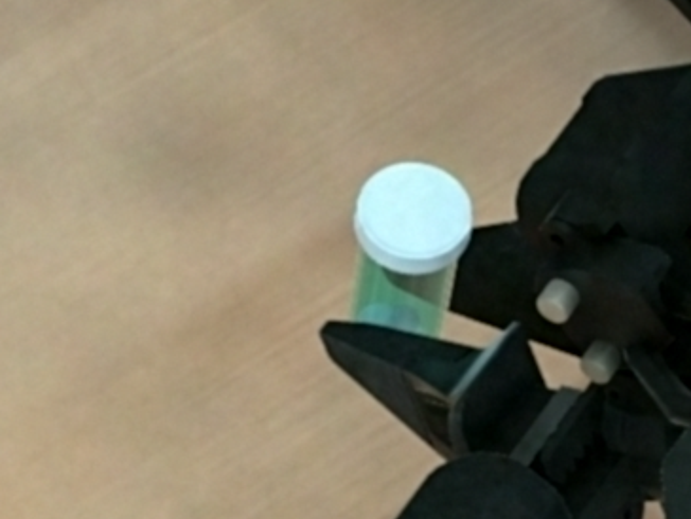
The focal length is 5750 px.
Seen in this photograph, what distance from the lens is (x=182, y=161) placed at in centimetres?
145.7

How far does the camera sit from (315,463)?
1412 millimetres

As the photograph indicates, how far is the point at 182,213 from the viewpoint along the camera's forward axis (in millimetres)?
1448

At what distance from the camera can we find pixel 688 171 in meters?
1.223

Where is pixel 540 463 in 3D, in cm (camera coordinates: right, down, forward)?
(4.3, 4.5, 125.9)

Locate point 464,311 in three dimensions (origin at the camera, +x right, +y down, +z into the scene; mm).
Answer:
(28, 12, 1337)

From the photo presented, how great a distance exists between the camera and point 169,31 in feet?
4.851

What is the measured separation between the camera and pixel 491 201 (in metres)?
1.458

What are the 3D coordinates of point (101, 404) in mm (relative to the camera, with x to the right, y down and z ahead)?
(-60, 36, 1415)

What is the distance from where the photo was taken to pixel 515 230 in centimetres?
131.9

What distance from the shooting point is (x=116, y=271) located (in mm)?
1437

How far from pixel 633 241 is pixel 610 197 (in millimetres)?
10

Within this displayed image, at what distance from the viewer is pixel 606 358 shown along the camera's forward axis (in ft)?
3.991
